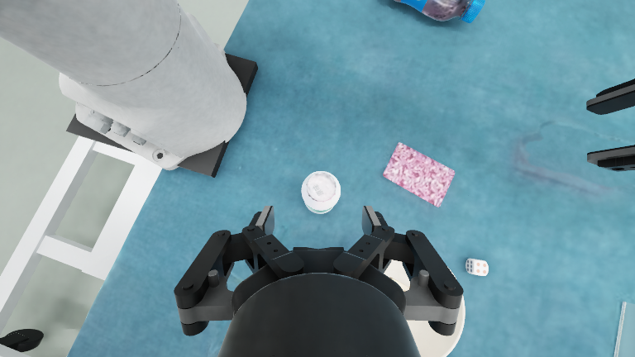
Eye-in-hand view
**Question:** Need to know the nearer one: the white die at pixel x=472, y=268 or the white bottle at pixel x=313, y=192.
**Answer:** white bottle

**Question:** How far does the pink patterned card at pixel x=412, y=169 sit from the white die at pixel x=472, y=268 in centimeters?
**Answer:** 13.8

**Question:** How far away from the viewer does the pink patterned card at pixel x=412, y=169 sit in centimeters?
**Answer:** 33.7

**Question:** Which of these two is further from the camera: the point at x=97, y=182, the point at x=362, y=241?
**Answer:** point at x=97, y=182

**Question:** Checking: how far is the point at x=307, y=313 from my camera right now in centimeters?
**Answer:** 7.4

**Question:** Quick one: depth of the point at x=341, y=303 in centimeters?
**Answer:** 7.8

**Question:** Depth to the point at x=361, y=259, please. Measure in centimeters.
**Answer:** 12.7

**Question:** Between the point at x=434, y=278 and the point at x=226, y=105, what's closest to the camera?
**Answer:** point at x=434, y=278

